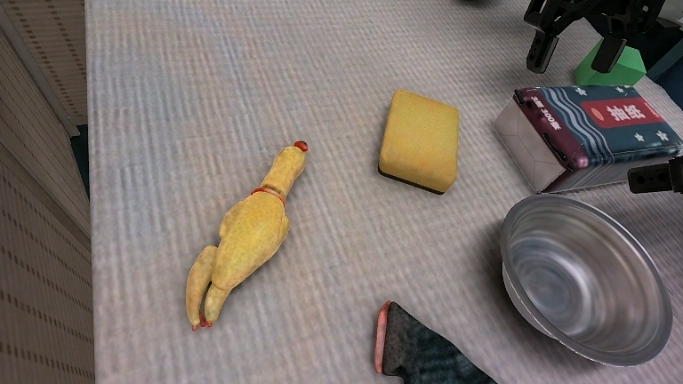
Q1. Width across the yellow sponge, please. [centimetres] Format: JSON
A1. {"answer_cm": 7.0}

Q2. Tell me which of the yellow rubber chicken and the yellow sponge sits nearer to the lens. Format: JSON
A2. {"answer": "yellow rubber chicken"}

